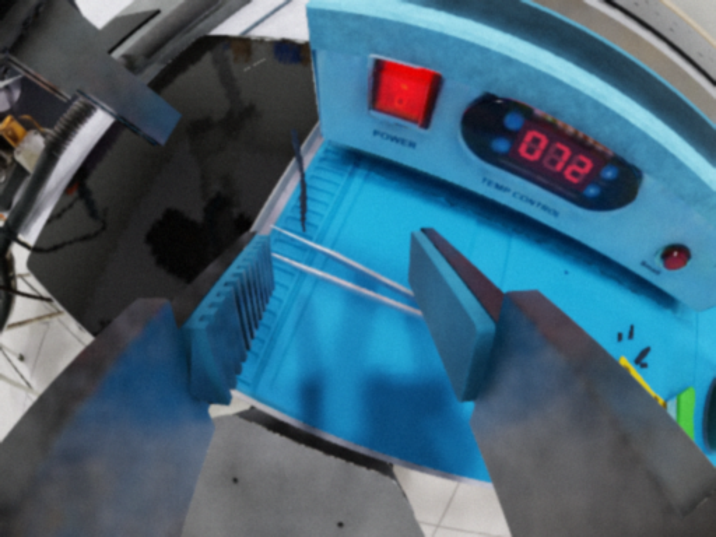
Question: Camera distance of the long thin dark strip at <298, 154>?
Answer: 15 cm or so.

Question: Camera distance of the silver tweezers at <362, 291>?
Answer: 13 cm or so.

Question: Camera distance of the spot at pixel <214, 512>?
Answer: 41 cm or so.

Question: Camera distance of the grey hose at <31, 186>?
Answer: 14 cm or so.

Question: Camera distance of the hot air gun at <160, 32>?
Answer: 18 cm or so.

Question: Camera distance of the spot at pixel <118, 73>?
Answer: 8 cm or so.

